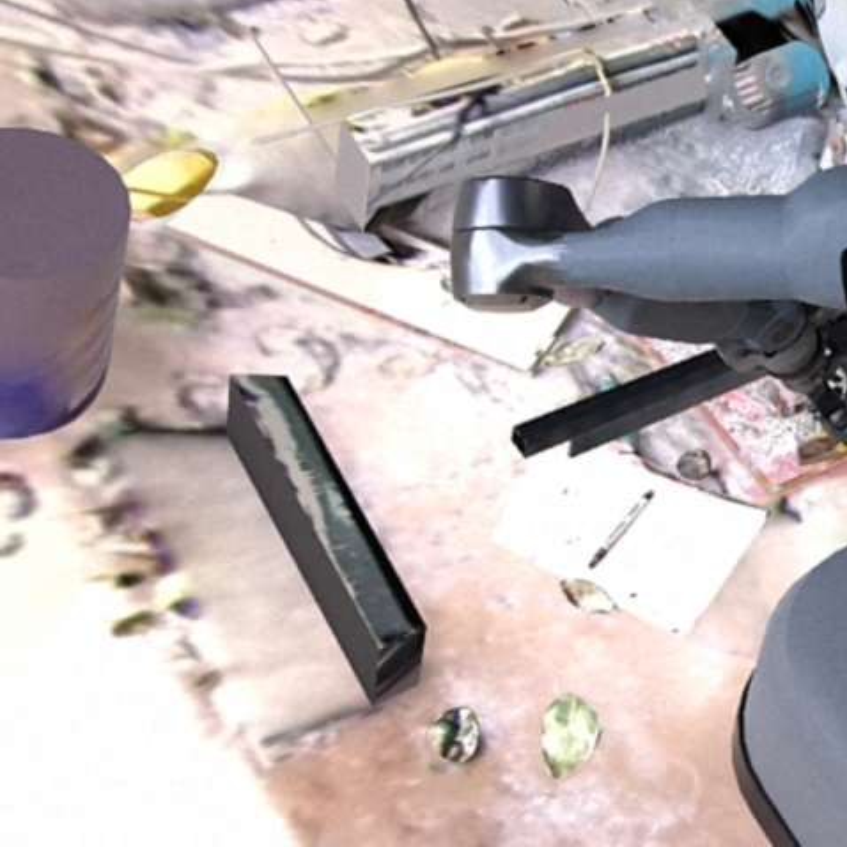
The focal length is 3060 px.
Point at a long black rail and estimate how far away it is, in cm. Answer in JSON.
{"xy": [532, 442], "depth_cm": 310.9}
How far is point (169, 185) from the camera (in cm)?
344.1
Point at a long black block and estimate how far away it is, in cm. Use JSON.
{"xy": [275, 436], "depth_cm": 311.9}
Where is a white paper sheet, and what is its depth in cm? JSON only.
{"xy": [658, 578], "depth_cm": 319.4}
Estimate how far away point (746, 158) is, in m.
3.510
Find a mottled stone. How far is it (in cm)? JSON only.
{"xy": [450, 738], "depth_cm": 301.1}
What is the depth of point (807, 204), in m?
2.521
